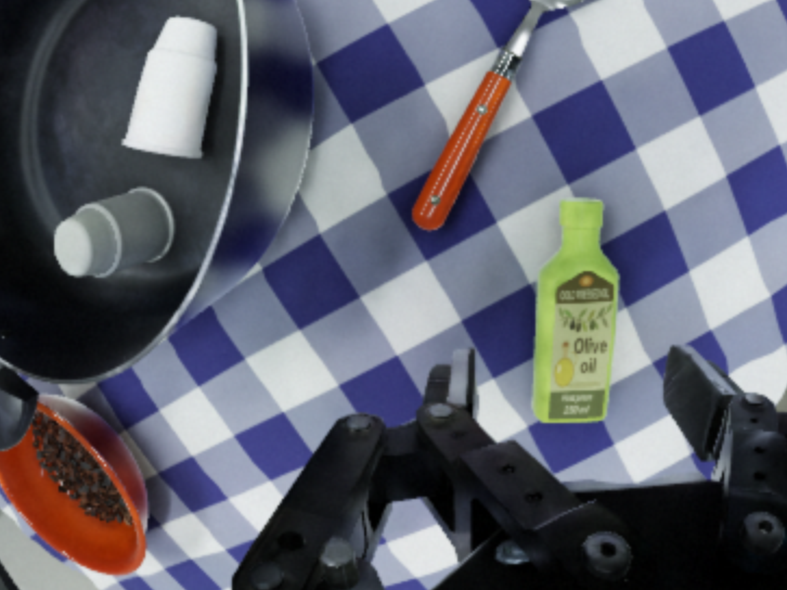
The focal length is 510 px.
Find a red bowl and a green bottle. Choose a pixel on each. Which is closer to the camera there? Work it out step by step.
Red bowl: at (94, 552), depth ≈ 28.4 cm
Green bottle: at (569, 322), depth ≈ 25.1 cm
Comparison: 25.1 < 28.4
Answer: green bottle
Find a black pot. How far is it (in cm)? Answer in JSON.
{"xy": [3, 174], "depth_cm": 23.5}
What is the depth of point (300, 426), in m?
0.299
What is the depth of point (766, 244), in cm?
27.3
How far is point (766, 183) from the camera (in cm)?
26.5
